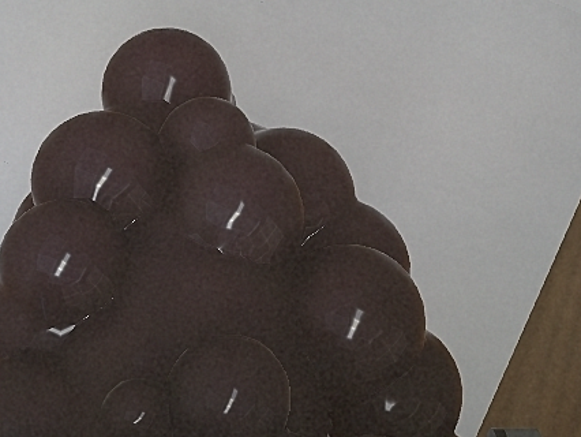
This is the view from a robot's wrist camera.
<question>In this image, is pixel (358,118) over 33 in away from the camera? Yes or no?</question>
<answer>no</answer>
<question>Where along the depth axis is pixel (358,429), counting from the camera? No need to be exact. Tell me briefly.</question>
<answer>Measured from the camera, pixel (358,429) is 6 in away.</answer>
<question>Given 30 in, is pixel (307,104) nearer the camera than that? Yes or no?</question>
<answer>yes</answer>
